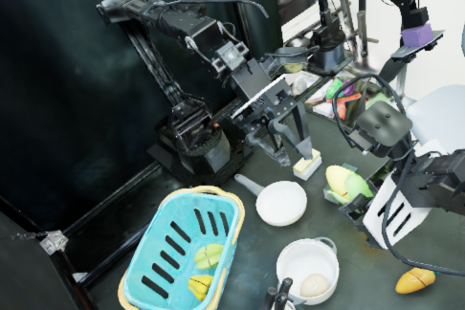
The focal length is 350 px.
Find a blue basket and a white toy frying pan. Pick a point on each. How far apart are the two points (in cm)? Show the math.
Blue basket: at (133, 289), depth ~ 63.8 cm
White toy frying pan: at (292, 198), depth ~ 82.5 cm
Gap in the image plane ~ 34.5 cm
Depth gap = 82.5 - 63.8 = 18.7 cm
Straight-line distance = sqrt(gap in the image plane**2 + depth gap**2) = sqrt(34.5**2 + 18.7**2) = 39.2 cm
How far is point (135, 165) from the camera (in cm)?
103.2
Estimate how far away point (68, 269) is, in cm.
81.3
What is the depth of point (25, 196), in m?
0.798
